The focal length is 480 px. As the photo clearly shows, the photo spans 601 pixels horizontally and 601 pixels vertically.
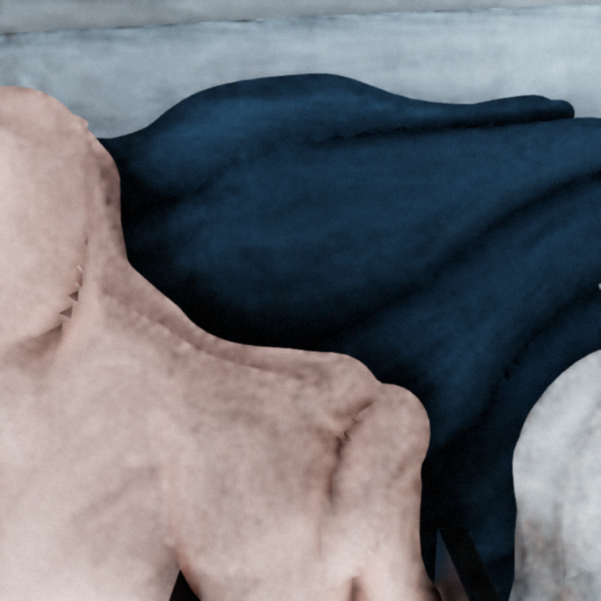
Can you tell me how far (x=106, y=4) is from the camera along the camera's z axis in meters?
0.142

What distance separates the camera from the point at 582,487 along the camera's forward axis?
0.085 m

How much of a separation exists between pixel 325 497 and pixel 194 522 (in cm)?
2.6

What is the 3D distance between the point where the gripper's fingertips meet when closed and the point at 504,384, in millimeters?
64

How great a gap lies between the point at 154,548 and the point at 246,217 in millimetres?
76

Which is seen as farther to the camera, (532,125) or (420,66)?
(420,66)

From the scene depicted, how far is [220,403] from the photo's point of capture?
0.304 ft

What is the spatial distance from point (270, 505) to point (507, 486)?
7.0 centimetres

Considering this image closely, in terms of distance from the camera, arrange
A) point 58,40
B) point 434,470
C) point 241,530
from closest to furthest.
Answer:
point 241,530
point 434,470
point 58,40

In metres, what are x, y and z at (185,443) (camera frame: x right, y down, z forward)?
(-0.022, 0.027, 0.090)

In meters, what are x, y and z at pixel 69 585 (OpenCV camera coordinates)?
(-0.049, 0.060, 0.101)

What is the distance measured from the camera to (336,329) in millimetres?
135

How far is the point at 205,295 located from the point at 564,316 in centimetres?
9.4

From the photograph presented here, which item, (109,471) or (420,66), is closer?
(109,471)

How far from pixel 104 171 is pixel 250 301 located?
50 millimetres

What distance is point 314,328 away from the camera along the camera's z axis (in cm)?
13.3

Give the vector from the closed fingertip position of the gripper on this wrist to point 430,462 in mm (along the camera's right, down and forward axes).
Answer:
(30, -19, 14)

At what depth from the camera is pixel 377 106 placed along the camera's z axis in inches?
4.47

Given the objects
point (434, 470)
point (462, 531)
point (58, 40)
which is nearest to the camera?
point (462, 531)

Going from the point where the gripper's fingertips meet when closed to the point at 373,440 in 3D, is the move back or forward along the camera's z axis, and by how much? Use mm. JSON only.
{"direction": "back", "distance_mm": 24}

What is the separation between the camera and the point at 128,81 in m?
0.162

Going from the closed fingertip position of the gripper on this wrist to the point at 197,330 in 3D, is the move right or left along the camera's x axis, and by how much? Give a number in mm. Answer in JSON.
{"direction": "left", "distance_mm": 32}

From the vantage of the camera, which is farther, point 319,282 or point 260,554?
point 319,282

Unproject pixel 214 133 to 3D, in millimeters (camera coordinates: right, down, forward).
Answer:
(-20, -39, 111)

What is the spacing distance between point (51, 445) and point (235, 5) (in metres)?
0.134

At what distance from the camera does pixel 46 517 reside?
0.330 ft

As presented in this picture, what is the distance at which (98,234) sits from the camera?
0.111 meters
